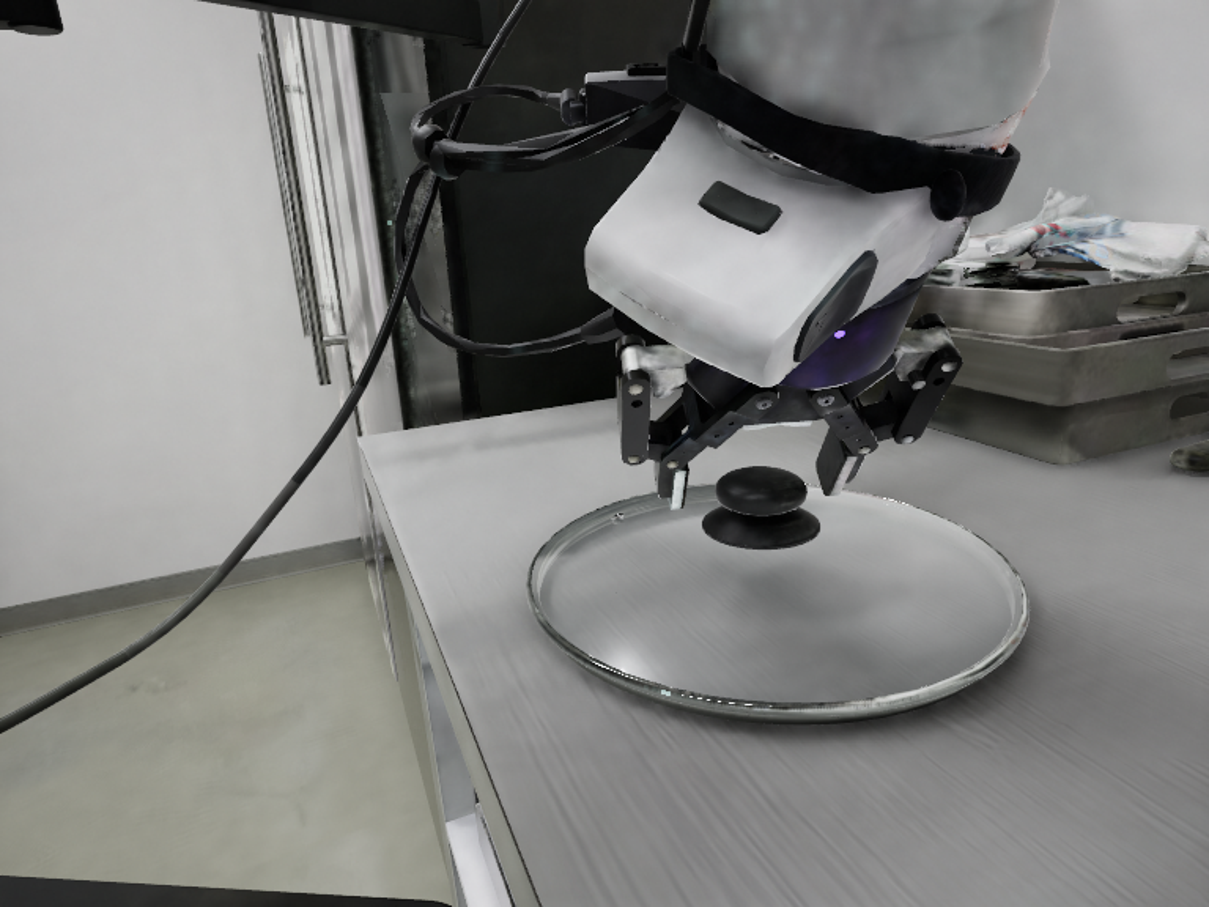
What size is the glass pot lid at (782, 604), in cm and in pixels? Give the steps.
Actual size ≈ 22.8 cm
Opposite edges: (547, 539), (1000, 664)
Size in pixels = √((1000 - 547)² + (664 - 539)²) = 470 px
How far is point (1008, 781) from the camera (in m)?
0.243
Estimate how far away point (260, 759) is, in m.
1.648
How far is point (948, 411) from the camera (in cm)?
61.0
